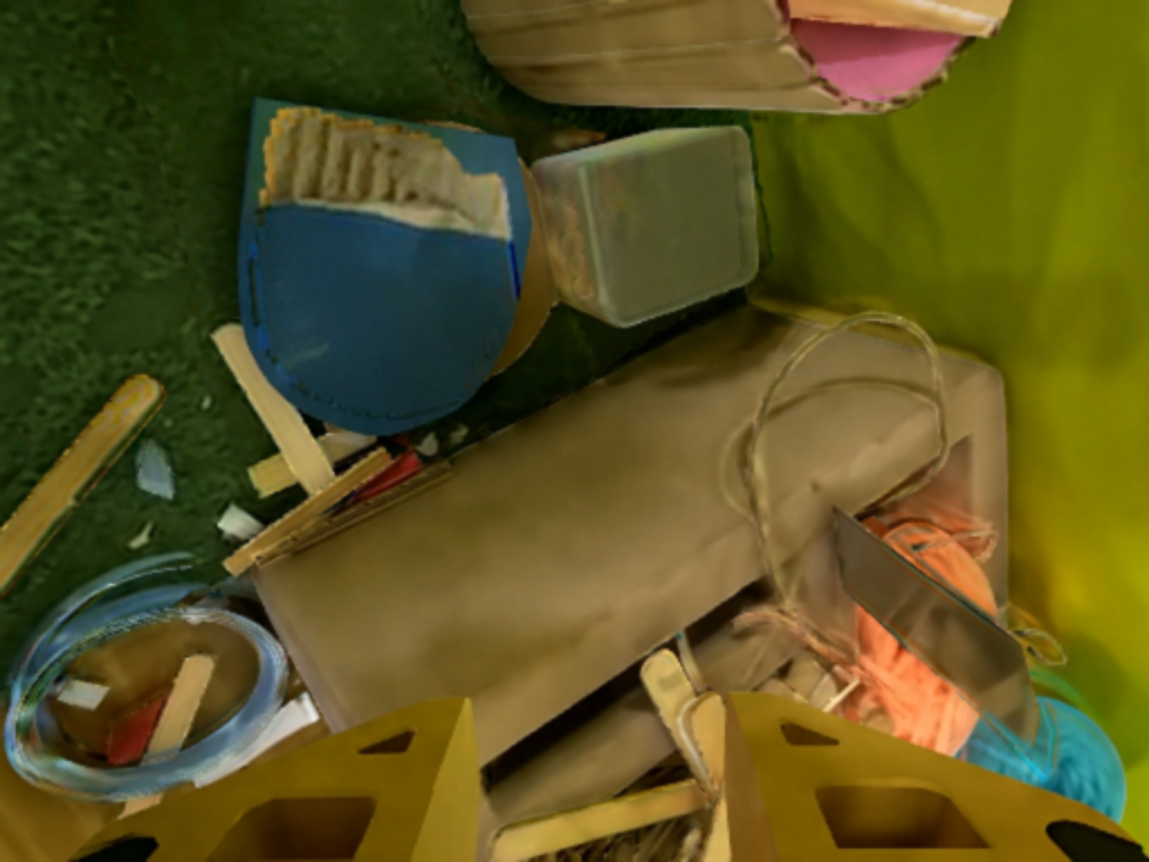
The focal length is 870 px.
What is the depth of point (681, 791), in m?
0.213
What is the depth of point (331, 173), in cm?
21.1
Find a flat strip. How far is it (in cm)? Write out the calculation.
Location: (993, 661)
Endpoints: (913, 653), (961, 599)
Apparent span = √((961 - 913)² + (653 - 599)²) = 72 px
Real span ≈ 1.9 cm
Depth = focal length × real span / apparent span = 870 × 1.9 / 72 = 23.0 cm
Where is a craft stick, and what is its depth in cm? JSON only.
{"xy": [104, 429], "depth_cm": 20.4}
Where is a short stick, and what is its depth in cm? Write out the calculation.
Location: (272, 407)
Endpoints: (223, 323), (322, 486)
Apparent span = √((322 - 223)² + (486 - 323)²) = 191 px
Real span ≈ 5.0 cm
Depth = focal length × real span / apparent span = 870 × 5.0 / 191 = 22.8 cm
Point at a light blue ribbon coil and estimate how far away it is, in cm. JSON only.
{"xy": [23, 714], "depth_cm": 21.1}
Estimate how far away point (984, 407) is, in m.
0.240
